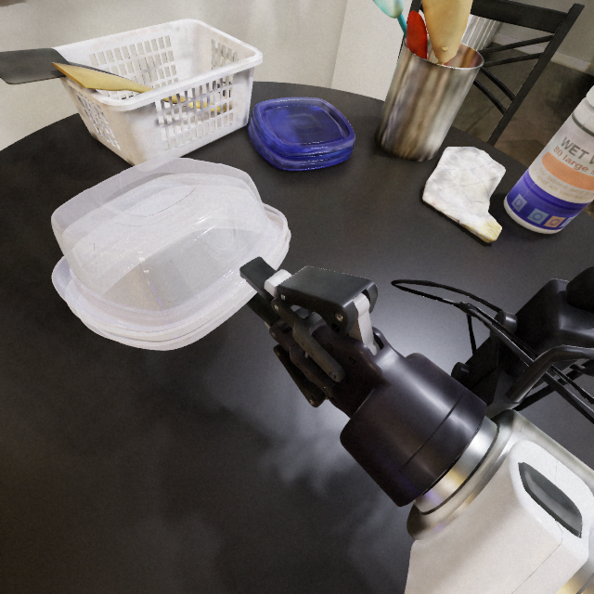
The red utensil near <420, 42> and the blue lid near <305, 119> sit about 21 cm from each other.
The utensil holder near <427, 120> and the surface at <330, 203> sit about 23 cm from each other.
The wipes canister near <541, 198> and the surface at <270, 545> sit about 60 cm from each other.
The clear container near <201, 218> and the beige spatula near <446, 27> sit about 48 cm from each other.
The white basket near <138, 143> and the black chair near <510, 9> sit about 118 cm from each other.
